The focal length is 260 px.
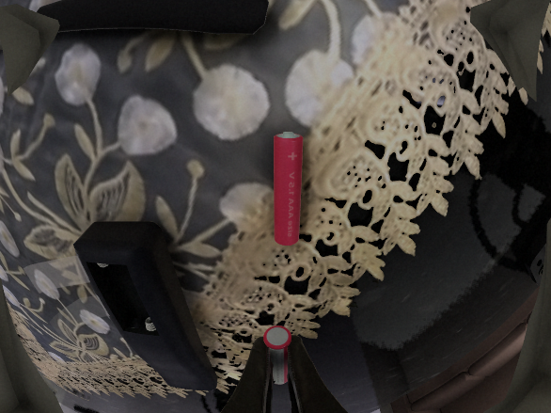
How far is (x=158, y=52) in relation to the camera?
0.076 meters

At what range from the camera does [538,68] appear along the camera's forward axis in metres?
0.074

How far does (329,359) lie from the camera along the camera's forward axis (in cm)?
17.3

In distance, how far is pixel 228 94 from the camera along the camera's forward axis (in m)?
0.085

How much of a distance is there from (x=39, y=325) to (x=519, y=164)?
1.298 feet

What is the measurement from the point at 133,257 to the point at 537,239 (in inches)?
10.14

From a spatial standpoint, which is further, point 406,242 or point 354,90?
point 406,242

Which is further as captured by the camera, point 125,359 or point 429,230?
point 125,359

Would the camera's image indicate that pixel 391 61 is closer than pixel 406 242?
Yes

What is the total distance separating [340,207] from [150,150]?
0.083 meters

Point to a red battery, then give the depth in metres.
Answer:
[287,153], 0.086 metres

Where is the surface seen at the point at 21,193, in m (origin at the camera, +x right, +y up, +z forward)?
(-0.144, 0.006, 0.098)

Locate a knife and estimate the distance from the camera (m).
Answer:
(249, 12), 0.065 m

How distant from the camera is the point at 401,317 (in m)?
0.154

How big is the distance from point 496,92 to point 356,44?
7.9cm

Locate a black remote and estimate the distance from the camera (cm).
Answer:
[165,338], 11.3 cm

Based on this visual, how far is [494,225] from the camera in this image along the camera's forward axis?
12.2 cm

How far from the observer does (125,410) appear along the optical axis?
10.37 inches

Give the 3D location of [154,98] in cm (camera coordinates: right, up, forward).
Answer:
(-4.5, 4.0, 8.4)

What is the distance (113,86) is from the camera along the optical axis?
0.080m
